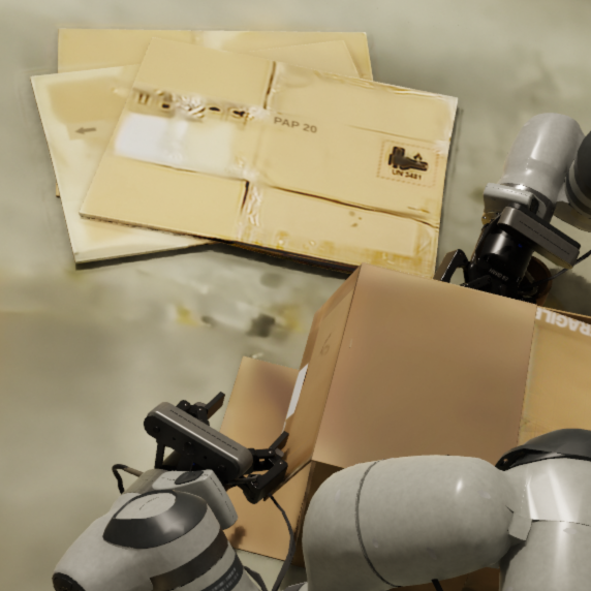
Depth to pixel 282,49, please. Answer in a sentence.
It's about 2.16 meters away.
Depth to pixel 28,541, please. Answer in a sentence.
It's about 1.59 meters away.
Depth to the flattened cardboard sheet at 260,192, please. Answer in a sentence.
It's about 1.95 meters away.
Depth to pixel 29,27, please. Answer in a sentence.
It's about 2.15 meters away.
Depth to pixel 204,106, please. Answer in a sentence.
It's about 2.05 meters away.
